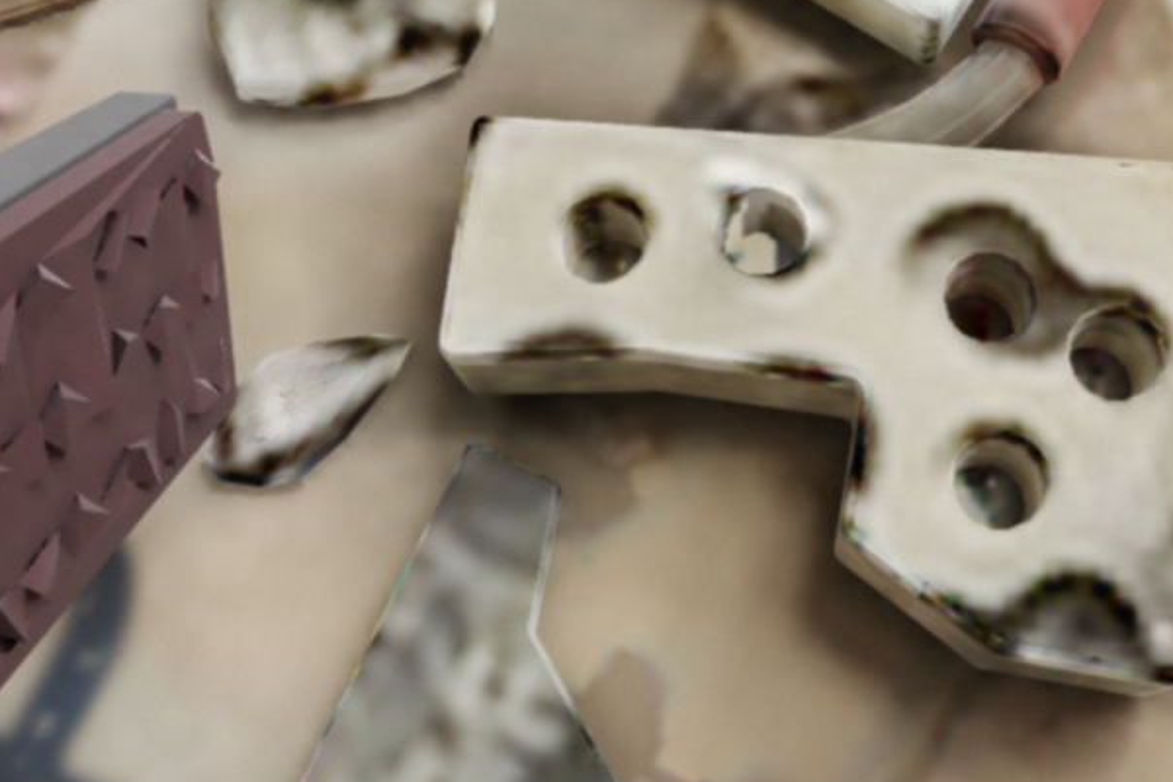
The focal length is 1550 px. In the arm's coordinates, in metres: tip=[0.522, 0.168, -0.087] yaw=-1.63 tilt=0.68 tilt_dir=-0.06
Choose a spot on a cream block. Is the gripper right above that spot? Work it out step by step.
Cream block: at (999, 337)
Where the gripper would land: (817, 332)
Error right in the image ≈ 0.014 m
Error up in the image ≈ 0.003 m
Image right, in the arm's axes = (cos(yaw), sin(yaw)) = (cos(-1.63), sin(-1.63)) = (-0.059, -0.998)
Image up, in the arm's axes = (-sin(yaw), cos(yaw)) = (0.998, -0.059)
Move = error right · image right + error up · image up = 0.014 · (-0.059, -0.998) + 0.003 · (0.998, -0.059) = (0.002, -0.014) m
Goal = tip + move = (0.522, 0.168) + (0.002, -0.014) = (0.524, 0.154) m
Length of the move = √(0.002² + (-0.014)²) = 0.014 m
Lined up (within 0.02 m)? 0.014 < 0.02, so yes
